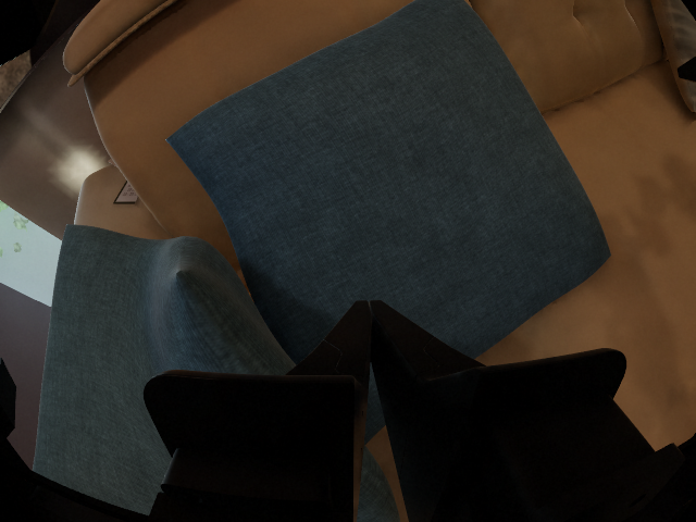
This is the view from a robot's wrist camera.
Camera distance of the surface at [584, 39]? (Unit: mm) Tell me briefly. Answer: It's roughly 404 millimetres from the lens.
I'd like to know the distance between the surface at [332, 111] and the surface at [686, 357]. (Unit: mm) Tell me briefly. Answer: Looks like 549 millimetres.
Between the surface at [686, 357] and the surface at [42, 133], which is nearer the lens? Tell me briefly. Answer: Closer: the surface at [686, 357]
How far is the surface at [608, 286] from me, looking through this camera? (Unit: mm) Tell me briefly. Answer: Its depth is about 363 millimetres.
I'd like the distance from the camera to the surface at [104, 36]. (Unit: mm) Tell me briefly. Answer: 300 millimetres from the camera.
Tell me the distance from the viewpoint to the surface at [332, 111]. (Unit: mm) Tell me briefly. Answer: The surface at [332, 111] sits about 271 millimetres away.
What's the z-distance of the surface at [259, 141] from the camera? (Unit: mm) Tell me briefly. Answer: The surface at [259, 141] sits about 284 millimetres away.
